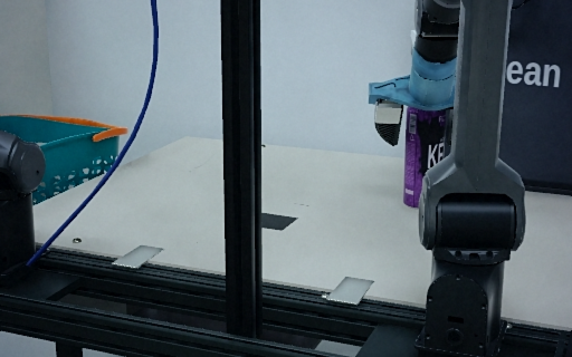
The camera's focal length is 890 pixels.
Query: The spot at (515, 44) vs the spot at (482, 144), which is nearer the lens?
Result: spot at (482, 144)
Query: depth of the spot at (105, 196)
Report lengths in m.
Result: 1.35
Query: Compute the depth of the spot at (256, 346) in camera coordinates. Report lengths in m.
Result: 0.89
Query: The spot at (482, 144) and the spot at (459, 224): distance, in m?
Result: 0.08
Query: what is distance between the spot at (515, 44) and the spot at (194, 195)
Report lengths in m.
Result: 0.53
Query: Who's closer to the camera, the spot at (121, 229) or the spot at (459, 224)?
Result: spot at (459, 224)
Query: How far from the camera would you say the spot at (194, 195) is, in m?
Result: 1.36
Query: Distance, the spot at (256, 346) to the spot at (121, 229), in m?
Result: 0.39
